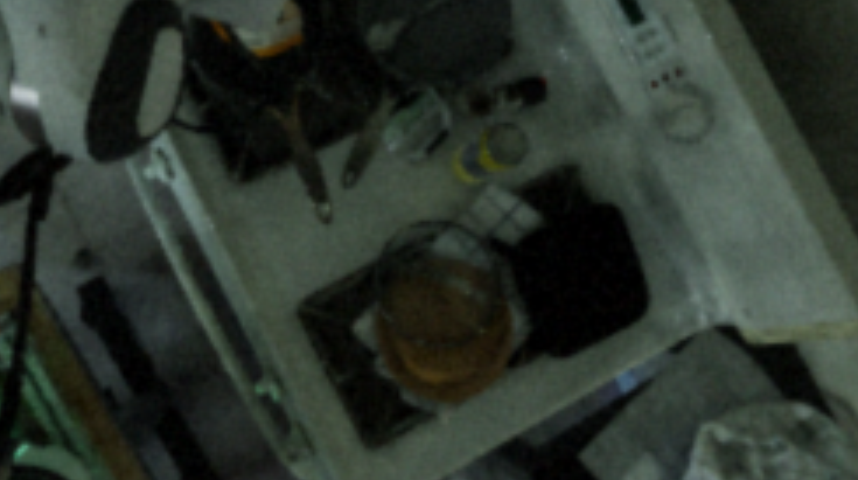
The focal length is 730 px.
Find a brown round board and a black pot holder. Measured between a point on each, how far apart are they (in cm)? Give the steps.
Brown round board: at (446, 383), depth ≈ 92.9 cm
Black pot holder: at (565, 289), depth ≈ 96.6 cm
Offset across the image ≈ 20.0 cm
Depth offset = 96.6 - 92.9 = 3.7 cm
Total distance = √(offset across the image² + depth offset²) = √(20.0² + 3.7²) = 20.3 cm
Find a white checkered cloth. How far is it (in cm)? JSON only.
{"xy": [499, 208], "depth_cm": 97.7}
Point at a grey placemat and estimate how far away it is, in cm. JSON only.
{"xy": [695, 376], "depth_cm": 119.5}
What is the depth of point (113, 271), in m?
1.824
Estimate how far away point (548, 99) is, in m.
1.039
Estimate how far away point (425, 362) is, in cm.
92.9
